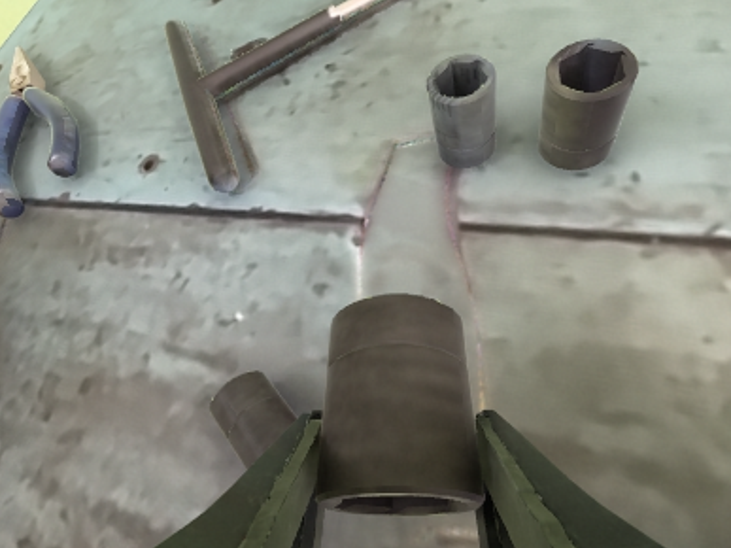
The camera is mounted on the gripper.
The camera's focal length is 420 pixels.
**Question:** Figure out the length of the dark socket at (391, 397). Report lengths in cm. No need to be exact.
**Answer:** 5 cm.

**Question:** Given the blue handled pliers at (27, 91) and the dark socket at (391, 397), return the one farther from the camera.
**Answer:** The blue handled pliers.

**Question:** The dark socket at (391, 397) — how wide is it in reality (cm)? No need to be exact.
**Answer:** 3 cm.

